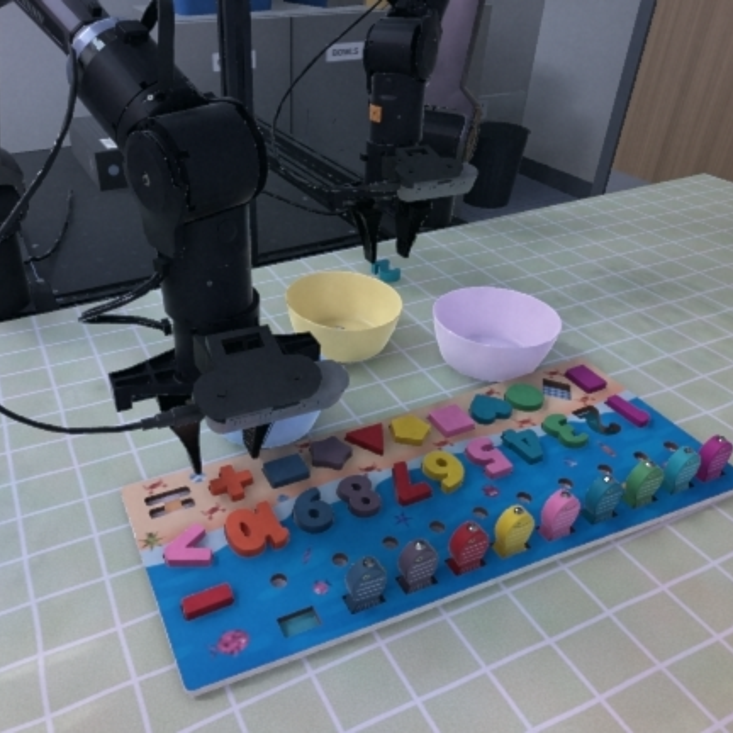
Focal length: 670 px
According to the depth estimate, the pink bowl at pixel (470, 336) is 693 mm from the camera.
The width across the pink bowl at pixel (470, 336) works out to 115 mm.
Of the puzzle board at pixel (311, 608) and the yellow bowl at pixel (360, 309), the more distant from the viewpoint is the yellow bowl.
